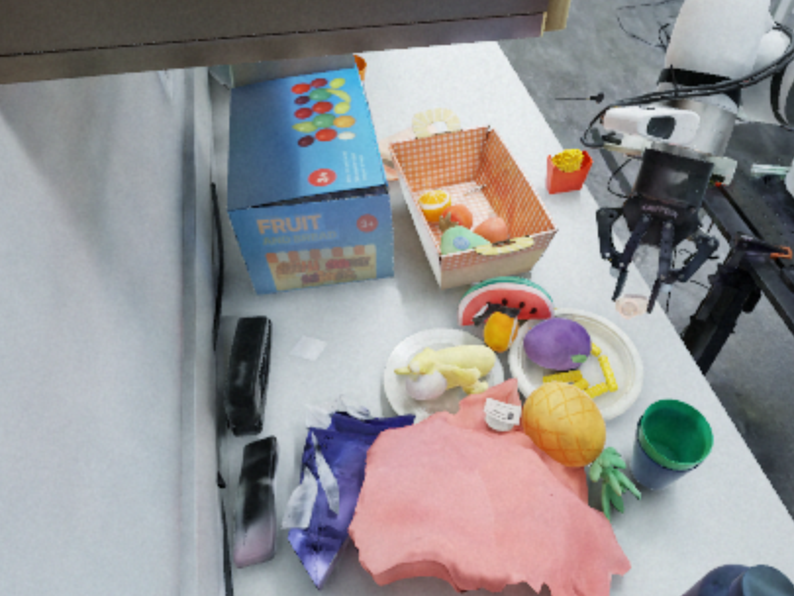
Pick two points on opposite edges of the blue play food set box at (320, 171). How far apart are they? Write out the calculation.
Real size ≈ 20.2 cm
Endpoints: (227, 181), (384, 165)
Size in pixels = √((384 - 227)² + (181 - 165)²) = 158 px
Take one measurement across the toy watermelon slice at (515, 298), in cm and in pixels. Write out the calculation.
Real size ≈ 12.5 cm
Endpoints: (458, 302), (549, 296)
Size in pixels = √((549 - 458)² + (302 - 296)²) = 91 px
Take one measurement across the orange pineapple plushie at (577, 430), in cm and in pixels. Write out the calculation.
Real size ≈ 7.8 cm
Endpoints: (554, 460), (597, 406)
Size in pixels = √((597 - 554)² + (460 - 406)²) = 69 px
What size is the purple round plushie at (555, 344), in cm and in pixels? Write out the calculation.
Real size ≈ 8.9 cm
Endpoints: (523, 344), (592, 344)
Size in pixels = 592 - 523 = 69 px
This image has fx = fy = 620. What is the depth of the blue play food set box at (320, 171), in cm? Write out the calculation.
Distance = focal length × real size / size in pixels = 620 × 20.2 / 158 = 79.3 cm
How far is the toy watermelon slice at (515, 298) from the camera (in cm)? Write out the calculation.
Distance = focal length × real size / size in pixels = 620 × 12.5 / 91 = 85.2 cm
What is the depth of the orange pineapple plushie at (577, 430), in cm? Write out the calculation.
Distance = focal length × real size / size in pixels = 620 × 7.8 / 69 = 70.1 cm
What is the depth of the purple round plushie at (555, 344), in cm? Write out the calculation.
Distance = focal length × real size / size in pixels = 620 × 8.9 / 69 = 80.0 cm
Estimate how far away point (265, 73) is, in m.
0.940
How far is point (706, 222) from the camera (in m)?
2.365
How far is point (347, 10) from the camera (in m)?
0.365
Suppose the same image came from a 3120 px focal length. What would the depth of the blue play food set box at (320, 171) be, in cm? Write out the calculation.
Distance = focal length × real size / size in pixels = 3120 × 20.2 / 158 = 398.9 cm
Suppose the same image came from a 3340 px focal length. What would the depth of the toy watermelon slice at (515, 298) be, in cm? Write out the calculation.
Distance = focal length × real size / size in pixels = 3340 × 12.5 / 91 = 458.8 cm
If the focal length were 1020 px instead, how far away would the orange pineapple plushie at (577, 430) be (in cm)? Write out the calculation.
Distance = focal length × real size / size in pixels = 1020 × 7.8 / 69 = 115.3 cm
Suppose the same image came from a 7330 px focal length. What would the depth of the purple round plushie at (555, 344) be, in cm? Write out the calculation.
Distance = focal length × real size / size in pixels = 7330 × 8.9 / 69 = 945.5 cm
